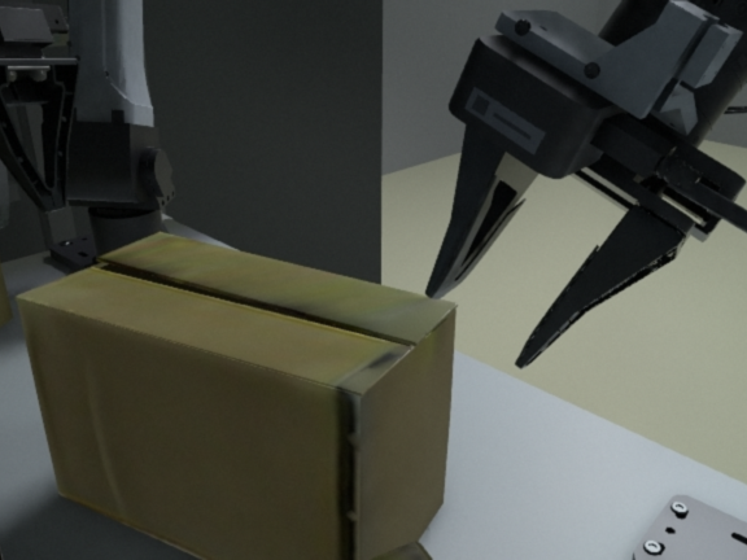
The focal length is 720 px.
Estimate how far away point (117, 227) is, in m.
0.644
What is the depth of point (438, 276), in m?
0.296
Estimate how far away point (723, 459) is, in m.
2.034
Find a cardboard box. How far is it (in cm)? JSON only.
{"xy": [263, 410], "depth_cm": 32.3}
